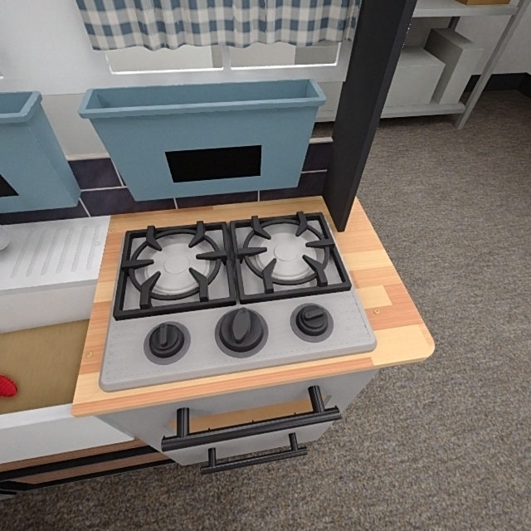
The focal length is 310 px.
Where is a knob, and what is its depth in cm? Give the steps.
Position in the image: (163, 345)
Edges: (155, 330), (177, 352)
Span in pixels = √((177 - 155)² + (352 - 330)²) = 31 px
Physical span ≈ 3.3 cm
Distance = focal length · physical span / span in pixels = 310 · 3.3 / 31 = 33.0 cm
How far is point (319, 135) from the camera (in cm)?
164.5
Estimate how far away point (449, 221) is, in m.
1.253
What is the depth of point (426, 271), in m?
1.088
